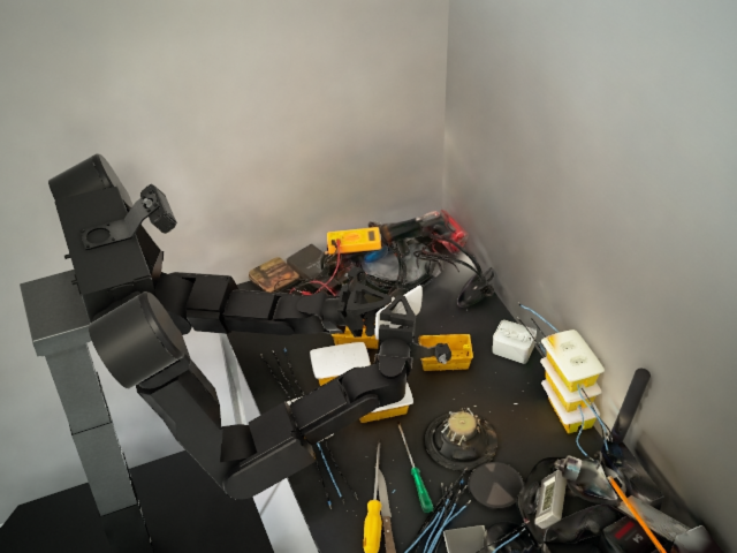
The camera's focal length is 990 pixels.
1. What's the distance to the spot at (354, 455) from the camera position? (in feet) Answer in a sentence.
From where the picture was taken, the spot at (354, 455) is about 6.4 ft away.
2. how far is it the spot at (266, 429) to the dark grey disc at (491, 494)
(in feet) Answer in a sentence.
The dark grey disc at (491, 494) lies at a distance from the spot at (266, 429) of about 1.5 ft.
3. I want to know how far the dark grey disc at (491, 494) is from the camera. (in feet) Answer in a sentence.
The z-distance from the camera to the dark grey disc at (491, 494) is 6.1 ft.
